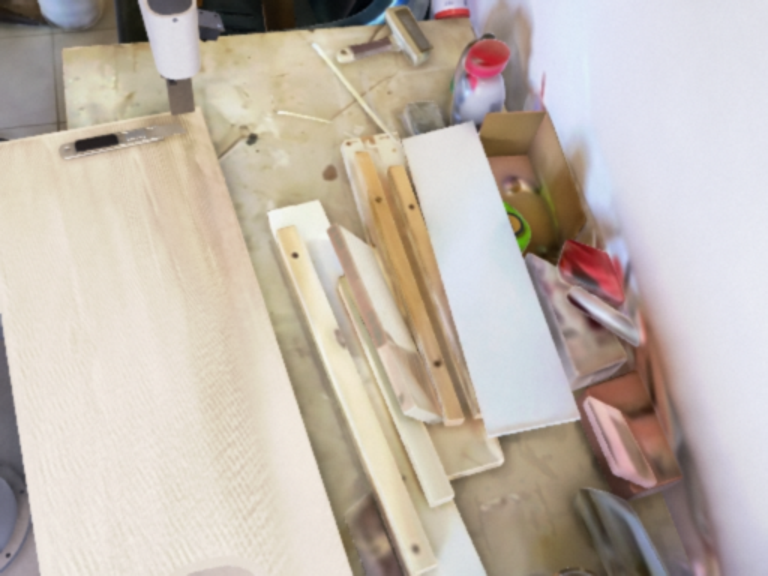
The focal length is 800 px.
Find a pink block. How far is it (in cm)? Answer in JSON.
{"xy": [636, 464], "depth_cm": 81.0}
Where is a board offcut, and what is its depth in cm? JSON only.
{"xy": [399, 365], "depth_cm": 81.4}
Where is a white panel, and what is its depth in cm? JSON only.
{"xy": [495, 326], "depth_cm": 87.2}
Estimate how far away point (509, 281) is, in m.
0.899
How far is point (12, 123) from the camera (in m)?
1.976
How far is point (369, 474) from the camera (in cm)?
81.8
